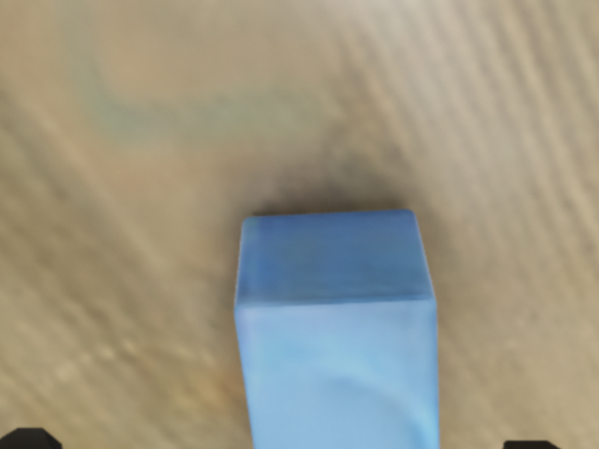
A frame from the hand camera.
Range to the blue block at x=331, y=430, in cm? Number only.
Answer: 14.8
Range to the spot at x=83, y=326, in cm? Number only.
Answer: 17.4
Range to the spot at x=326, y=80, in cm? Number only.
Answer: 15.3
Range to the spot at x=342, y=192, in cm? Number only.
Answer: 16.2
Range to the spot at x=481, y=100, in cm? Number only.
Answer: 15.5
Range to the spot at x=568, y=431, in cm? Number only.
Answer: 18.6
